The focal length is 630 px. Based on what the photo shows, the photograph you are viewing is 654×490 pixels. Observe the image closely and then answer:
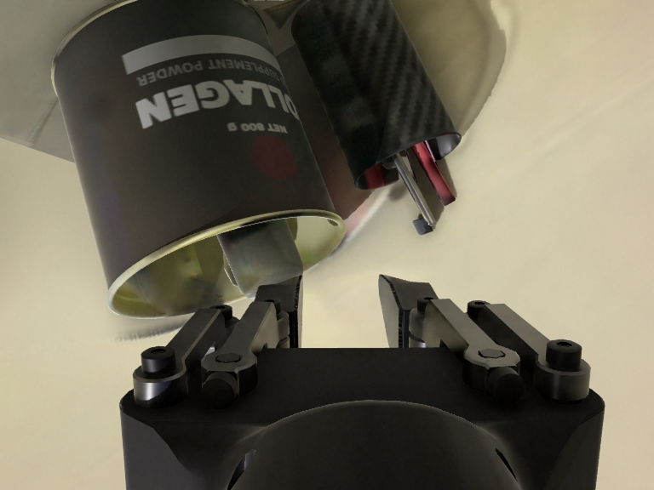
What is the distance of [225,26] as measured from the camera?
1.096 feet

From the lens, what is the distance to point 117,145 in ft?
1.008

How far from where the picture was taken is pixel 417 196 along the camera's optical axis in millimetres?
385

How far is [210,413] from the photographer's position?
116mm

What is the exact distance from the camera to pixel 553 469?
109mm

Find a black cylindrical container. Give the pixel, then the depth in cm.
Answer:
(358, 102), 35.5 cm

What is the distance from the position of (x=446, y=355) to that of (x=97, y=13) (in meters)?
0.273

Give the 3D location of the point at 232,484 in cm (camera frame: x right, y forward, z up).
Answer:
(-1.5, 9.9, -3.7)

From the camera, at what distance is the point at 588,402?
0.394ft

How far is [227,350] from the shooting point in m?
0.129

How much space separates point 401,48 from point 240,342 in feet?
0.887

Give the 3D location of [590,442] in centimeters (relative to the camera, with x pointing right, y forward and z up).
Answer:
(4.9, 11.7, -3.7)

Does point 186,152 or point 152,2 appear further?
point 152,2

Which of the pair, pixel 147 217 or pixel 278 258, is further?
pixel 278 258

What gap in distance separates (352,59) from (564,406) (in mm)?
275

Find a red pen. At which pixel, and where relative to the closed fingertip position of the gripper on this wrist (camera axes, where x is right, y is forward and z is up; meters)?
(444,192), offset (0.067, 0.152, 0.046)

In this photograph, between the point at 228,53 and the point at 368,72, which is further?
the point at 368,72

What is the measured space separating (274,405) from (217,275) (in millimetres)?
297

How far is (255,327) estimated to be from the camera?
0.141 meters
